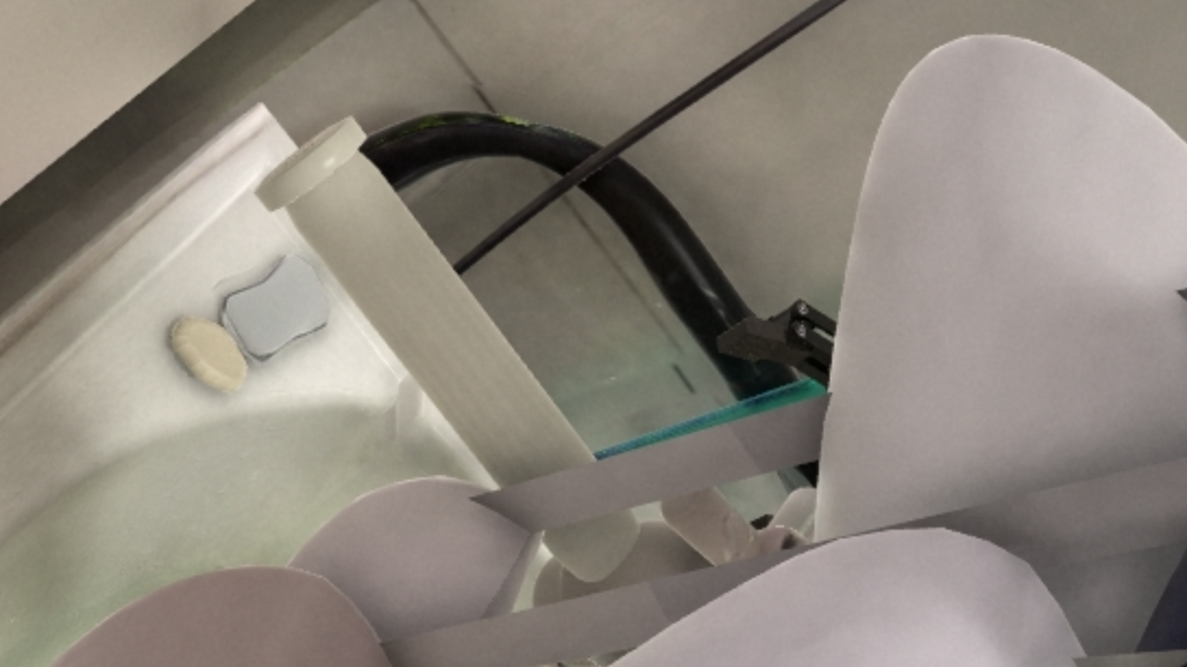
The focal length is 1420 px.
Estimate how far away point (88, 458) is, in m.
0.58
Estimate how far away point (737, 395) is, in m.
0.82
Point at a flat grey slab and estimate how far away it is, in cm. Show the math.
Location: (255, 312)
Opposite edges: (258, 283), (296, 339)
Span in pixels = √((296 − 258)² + (339 − 283)²) = 68 px
True span ≈ 3.2 cm
Depth = focal length × true span / span in pixels = 1420 × 3.2 / 68 = 66.8 cm
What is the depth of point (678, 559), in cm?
35.2
